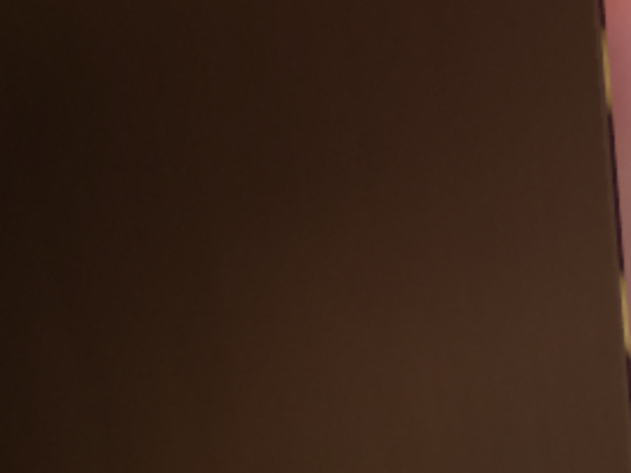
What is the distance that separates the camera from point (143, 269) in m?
0.302

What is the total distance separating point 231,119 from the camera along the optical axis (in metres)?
0.296

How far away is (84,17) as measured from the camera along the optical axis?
281mm

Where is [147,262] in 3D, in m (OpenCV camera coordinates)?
(-0.023, 0.004, 0.302)

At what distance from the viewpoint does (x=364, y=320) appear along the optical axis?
0.319 meters

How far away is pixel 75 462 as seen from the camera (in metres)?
0.313

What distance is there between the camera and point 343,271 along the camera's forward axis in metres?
0.314

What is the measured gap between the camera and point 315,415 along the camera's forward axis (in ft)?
1.064

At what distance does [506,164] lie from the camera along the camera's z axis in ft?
1.035

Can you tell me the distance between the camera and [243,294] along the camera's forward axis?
310mm
